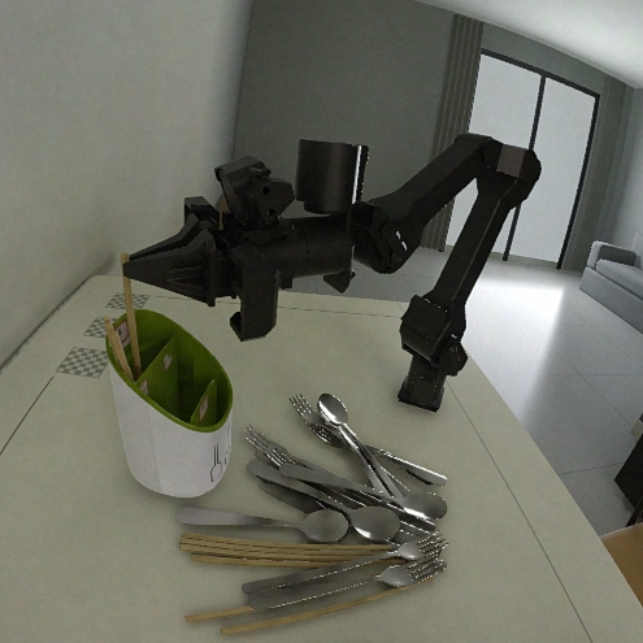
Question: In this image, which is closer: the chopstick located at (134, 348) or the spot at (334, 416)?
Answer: The chopstick located at (134, 348)

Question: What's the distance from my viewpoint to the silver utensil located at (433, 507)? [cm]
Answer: Around 41.5 centimetres

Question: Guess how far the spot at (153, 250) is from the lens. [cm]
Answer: Around 32.6 centimetres

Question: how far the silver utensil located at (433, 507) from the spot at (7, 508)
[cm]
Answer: Around 45.0 centimetres

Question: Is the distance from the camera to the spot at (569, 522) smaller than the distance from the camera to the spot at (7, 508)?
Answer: No

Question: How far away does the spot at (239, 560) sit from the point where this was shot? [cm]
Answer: Around 33.5 centimetres

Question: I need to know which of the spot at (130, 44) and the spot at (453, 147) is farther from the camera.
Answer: The spot at (130, 44)

